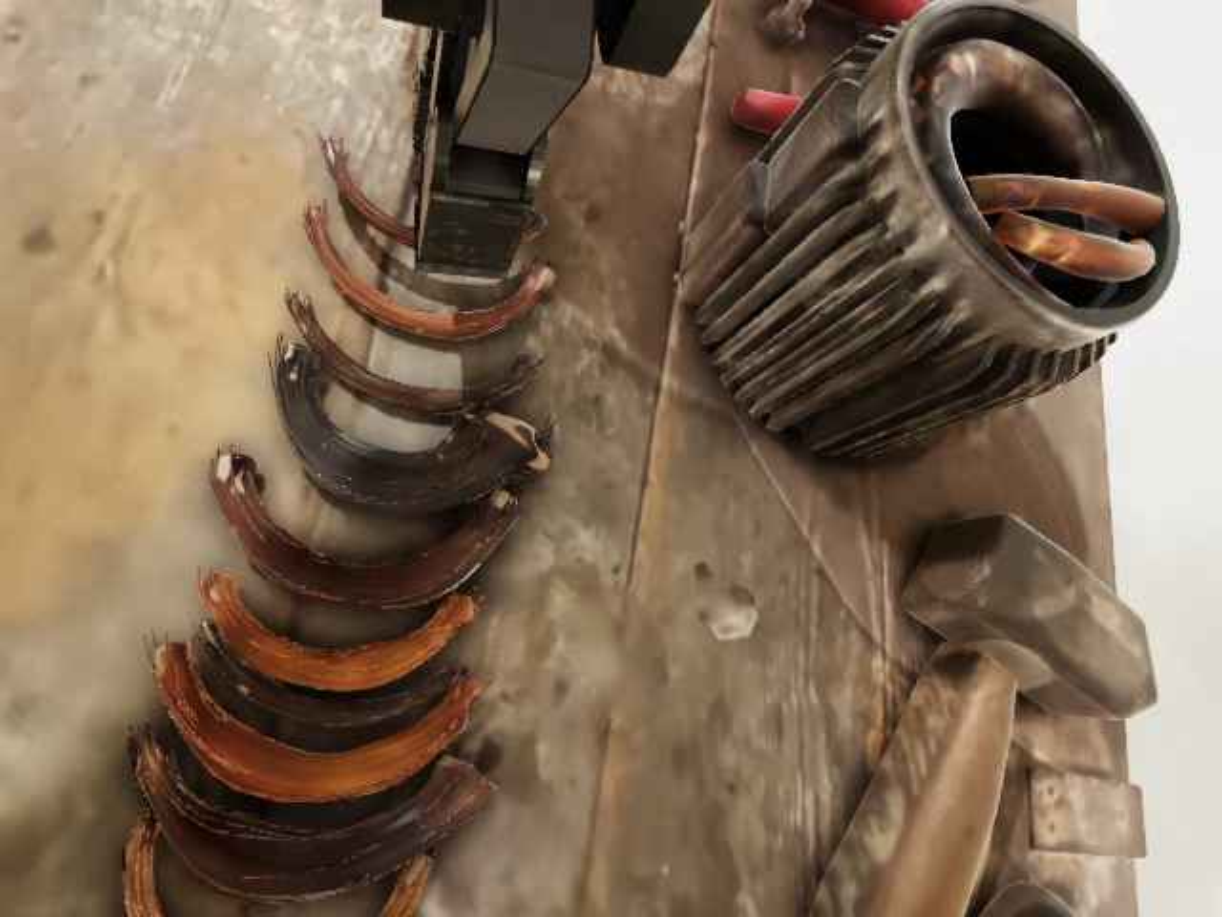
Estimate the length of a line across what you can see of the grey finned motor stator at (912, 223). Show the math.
Actual span ≈ 13.1 cm
Opposite edges: (800, 105), (1065, 383)
Span in the image = sqrt((1065 - 800)^2 + (383 - 105)^2) = 384 px
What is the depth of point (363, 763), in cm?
21.4
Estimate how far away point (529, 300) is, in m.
0.276
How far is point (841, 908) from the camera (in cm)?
23.9
